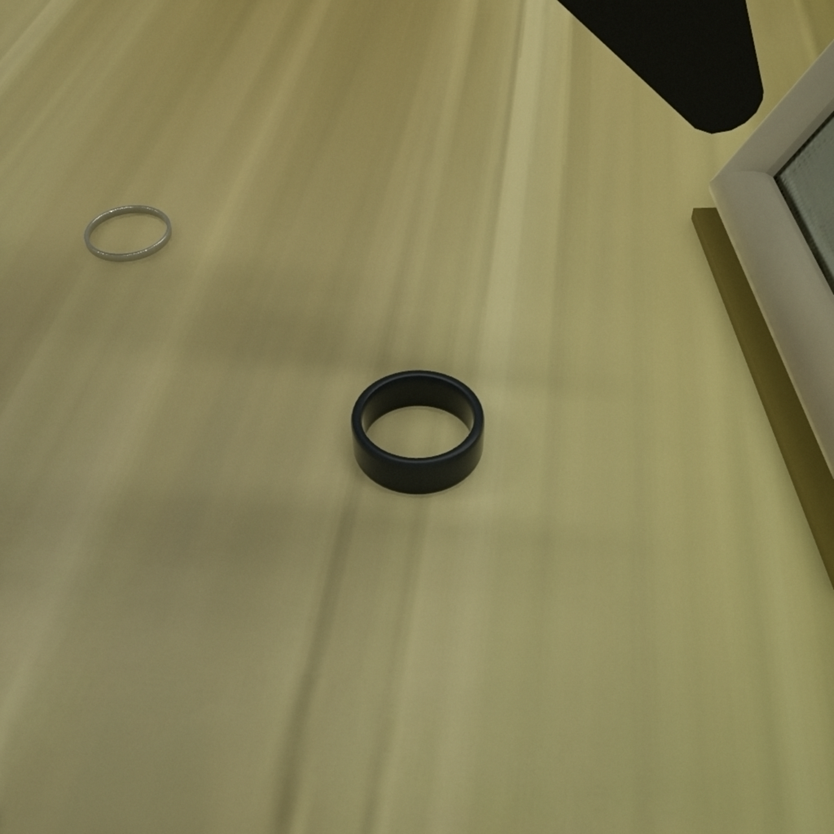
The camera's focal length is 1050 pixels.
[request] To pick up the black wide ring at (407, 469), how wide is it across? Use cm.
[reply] About 2 cm.
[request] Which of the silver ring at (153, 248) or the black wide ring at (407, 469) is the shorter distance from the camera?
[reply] The black wide ring.
